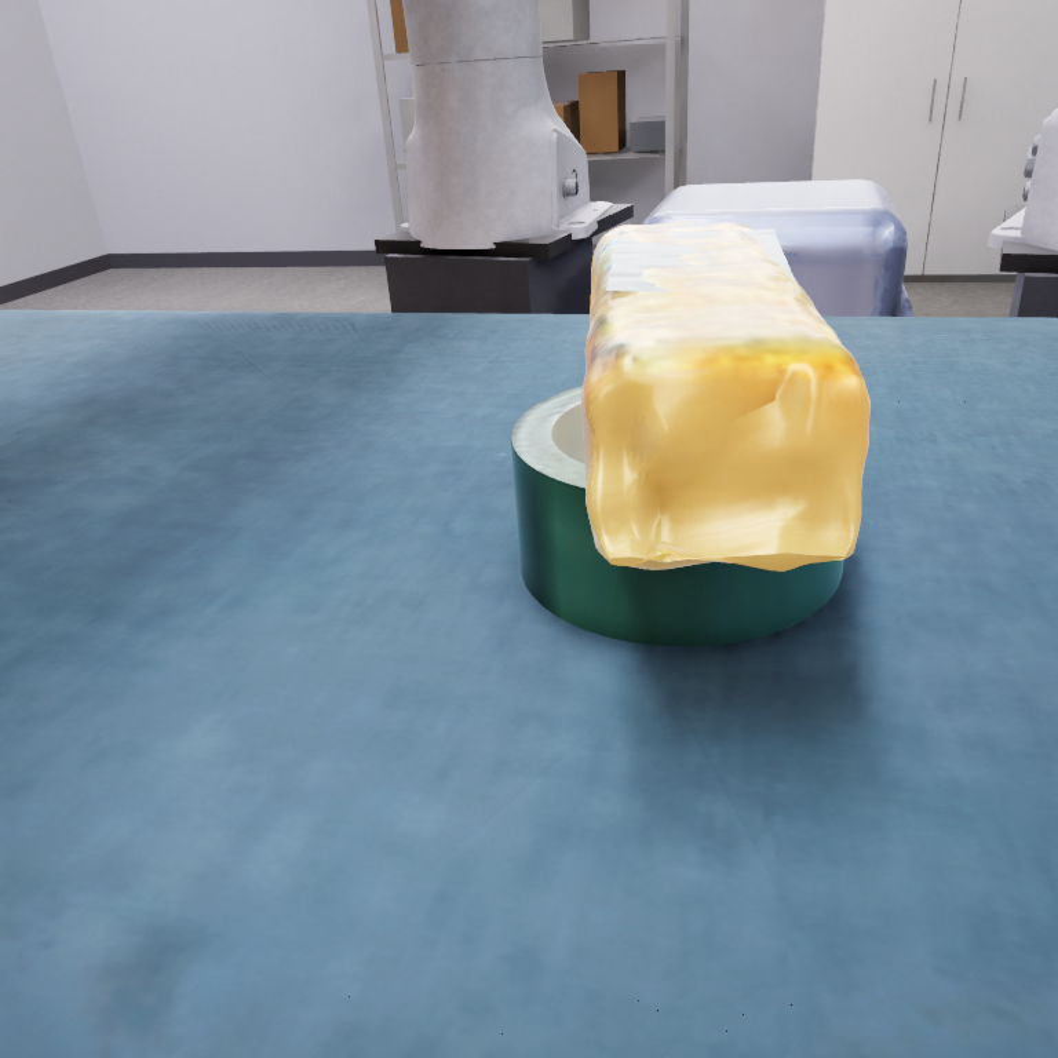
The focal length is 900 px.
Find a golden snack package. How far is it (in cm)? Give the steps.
Pixel: (689, 371)
Opposite edges: (581, 394), (869, 397)
Size in the image = sqrt((869 - 581)**2 + (397 - 394)**2) = 288 px
True size ~ 5.4 cm
Depth = focal length * true size / size in the image = 900 * 5.4 / 288 = 16.9 cm
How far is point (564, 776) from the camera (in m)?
0.201
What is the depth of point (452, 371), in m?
0.473
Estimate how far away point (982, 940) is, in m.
0.159
